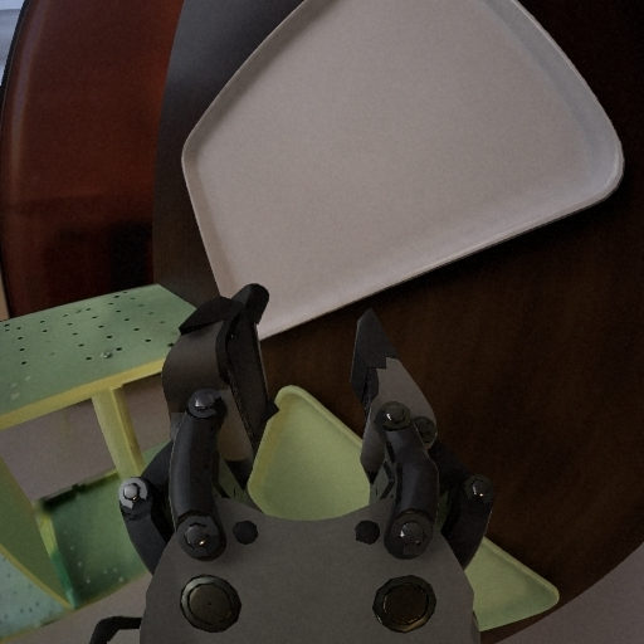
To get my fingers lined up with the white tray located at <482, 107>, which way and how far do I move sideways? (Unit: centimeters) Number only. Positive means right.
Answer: +8.8
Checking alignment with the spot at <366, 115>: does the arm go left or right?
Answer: right
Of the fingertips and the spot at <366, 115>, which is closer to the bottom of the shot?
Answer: the fingertips
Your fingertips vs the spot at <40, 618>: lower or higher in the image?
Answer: higher
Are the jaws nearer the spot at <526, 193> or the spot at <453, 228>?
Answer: spot at <453, 228>
